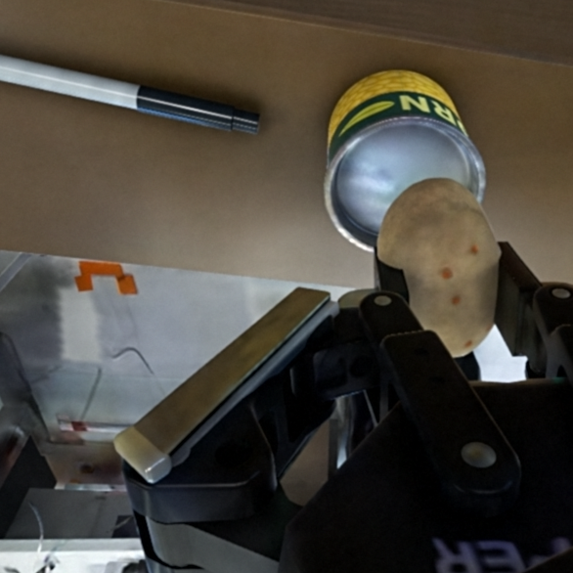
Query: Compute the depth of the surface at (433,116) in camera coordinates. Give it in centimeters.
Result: Approximately 18.7 centimeters
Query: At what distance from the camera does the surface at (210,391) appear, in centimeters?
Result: Approximately 9.4 centimeters
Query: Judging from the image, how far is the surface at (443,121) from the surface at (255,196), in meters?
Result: Approximately 0.120 meters
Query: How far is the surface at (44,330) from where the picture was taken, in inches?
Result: Approximately 63.4 inches
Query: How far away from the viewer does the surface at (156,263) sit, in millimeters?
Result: Approximately 313 millimeters
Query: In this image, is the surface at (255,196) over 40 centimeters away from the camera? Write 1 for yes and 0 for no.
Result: 0
